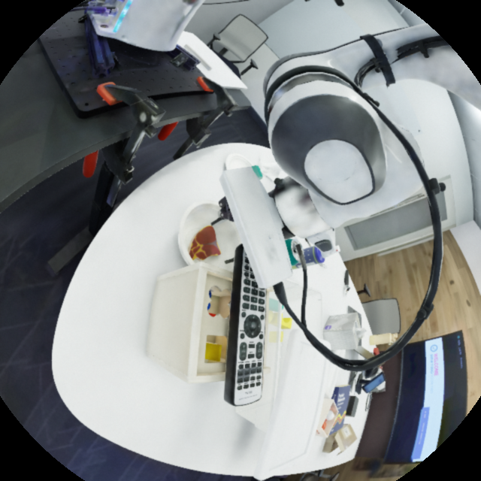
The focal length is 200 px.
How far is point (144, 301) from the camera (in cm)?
28.5
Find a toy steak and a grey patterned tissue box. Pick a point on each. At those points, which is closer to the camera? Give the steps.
Toy steak: pixel (202, 238), depth ≈ 38.1 cm
Grey patterned tissue box: pixel (346, 334), depth ≈ 60.5 cm
Depths: 38.1 < 60.5
Closer to the camera: toy steak
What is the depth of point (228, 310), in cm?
34.8
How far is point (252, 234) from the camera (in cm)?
20.1
